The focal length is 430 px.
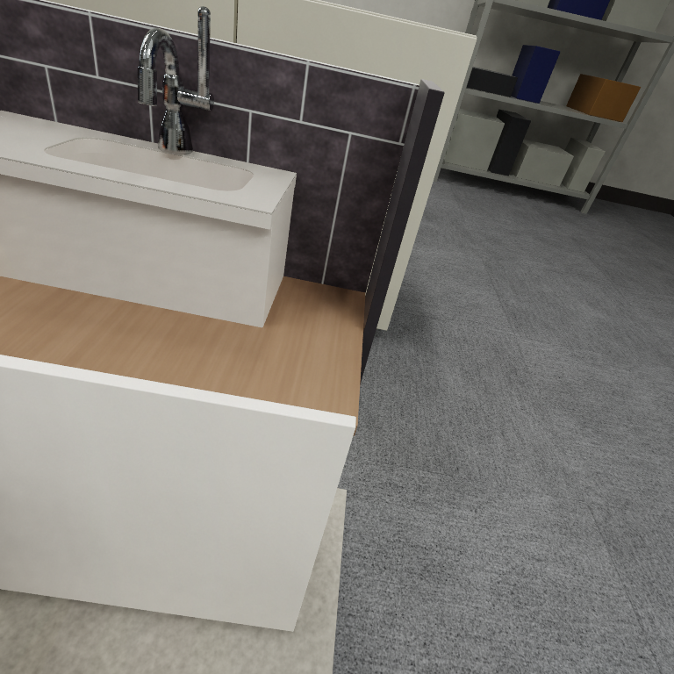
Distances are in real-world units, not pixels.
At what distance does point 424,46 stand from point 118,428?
2.741 ft

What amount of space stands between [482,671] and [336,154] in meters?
0.71

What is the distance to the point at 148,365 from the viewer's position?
34.8 cm

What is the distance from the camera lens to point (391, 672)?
0.58m

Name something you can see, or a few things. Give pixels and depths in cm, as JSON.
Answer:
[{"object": "white panel", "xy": [135, 519], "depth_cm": 43.4}]

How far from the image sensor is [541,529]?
808 mm

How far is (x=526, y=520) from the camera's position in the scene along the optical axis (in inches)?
32.17

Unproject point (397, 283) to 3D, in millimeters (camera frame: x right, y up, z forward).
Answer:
(156, 135, 1087)

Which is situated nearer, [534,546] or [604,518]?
[534,546]

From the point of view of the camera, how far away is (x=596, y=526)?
0.84m

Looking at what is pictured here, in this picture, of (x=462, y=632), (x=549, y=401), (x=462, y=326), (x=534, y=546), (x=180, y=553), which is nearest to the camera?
(x=180, y=553)

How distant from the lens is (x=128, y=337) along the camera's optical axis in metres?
0.37

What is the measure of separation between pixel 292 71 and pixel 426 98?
0.463ft

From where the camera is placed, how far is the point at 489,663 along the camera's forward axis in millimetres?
613

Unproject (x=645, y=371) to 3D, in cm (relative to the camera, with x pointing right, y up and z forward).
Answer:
(96.6, -10.9, 133.4)

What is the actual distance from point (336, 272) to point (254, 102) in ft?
0.63

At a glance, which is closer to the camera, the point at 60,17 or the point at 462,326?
the point at 60,17

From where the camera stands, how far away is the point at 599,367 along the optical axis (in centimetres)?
130.6
